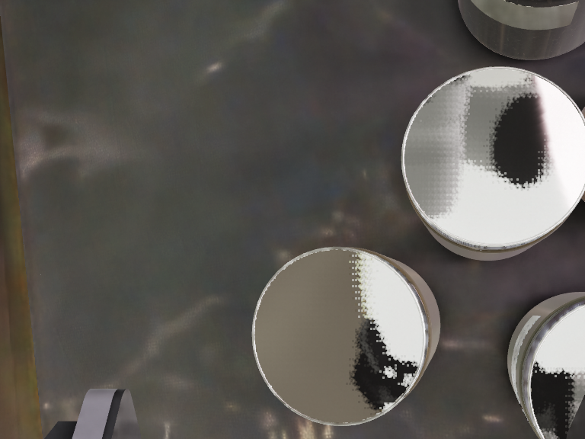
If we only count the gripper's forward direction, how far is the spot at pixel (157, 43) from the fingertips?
13.8 inches
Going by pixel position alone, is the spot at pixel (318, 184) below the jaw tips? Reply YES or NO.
NO
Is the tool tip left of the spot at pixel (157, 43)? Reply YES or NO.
NO
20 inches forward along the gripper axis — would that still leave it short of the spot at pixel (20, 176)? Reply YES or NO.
NO
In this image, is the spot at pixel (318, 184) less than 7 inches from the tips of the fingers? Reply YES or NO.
NO
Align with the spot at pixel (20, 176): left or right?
Left
